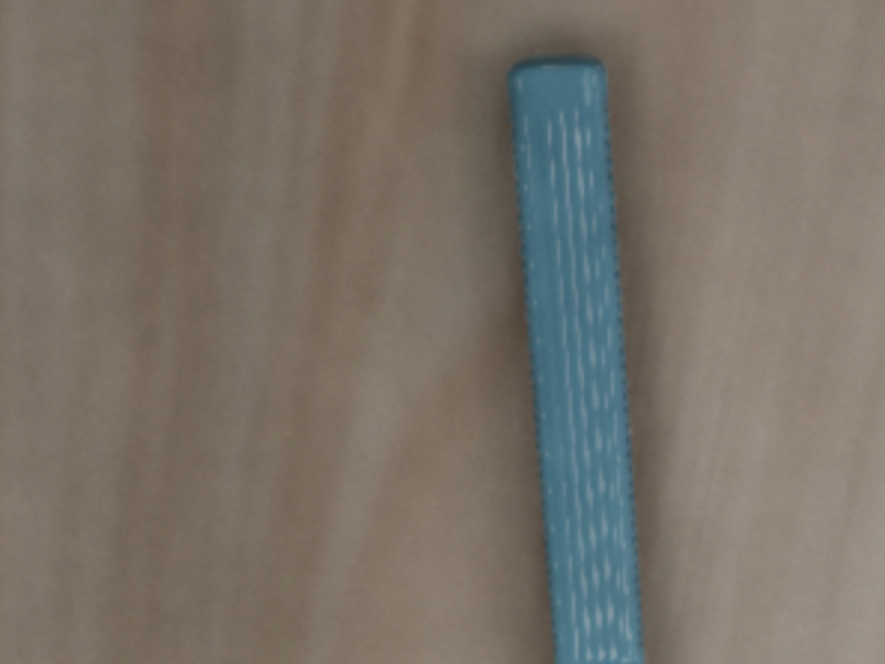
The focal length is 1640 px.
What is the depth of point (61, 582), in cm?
22.2
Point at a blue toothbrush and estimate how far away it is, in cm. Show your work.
Location: (555, 93)
Edge pixels: (539, 500), (634, 493)
Size in the image = √((634 - 539)² + (500 - 493)²) = 95 px
Real size ≈ 1.2 cm
Distance from the camera = focal length × real size / size in the image = 1640 × 1.2 / 95 = 20.7 cm
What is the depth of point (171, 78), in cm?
19.4
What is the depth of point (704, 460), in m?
0.216
